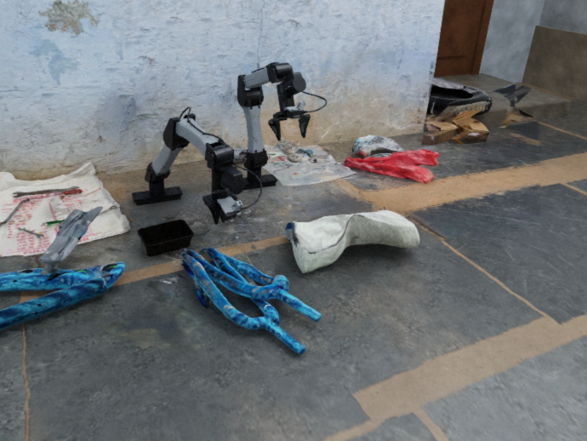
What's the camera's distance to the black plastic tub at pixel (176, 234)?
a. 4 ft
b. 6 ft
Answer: b.
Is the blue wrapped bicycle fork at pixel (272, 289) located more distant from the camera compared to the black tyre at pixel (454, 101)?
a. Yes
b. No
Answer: b.
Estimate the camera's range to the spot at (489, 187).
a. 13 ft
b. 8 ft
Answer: b.
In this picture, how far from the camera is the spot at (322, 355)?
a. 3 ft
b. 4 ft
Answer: b.
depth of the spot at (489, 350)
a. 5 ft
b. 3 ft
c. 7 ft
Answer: a.
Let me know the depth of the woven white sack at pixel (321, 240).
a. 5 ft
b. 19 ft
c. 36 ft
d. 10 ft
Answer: a.
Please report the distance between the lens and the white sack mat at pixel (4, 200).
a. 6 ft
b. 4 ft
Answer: a.
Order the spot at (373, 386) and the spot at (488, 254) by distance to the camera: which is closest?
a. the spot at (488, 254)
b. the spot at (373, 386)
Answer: b.
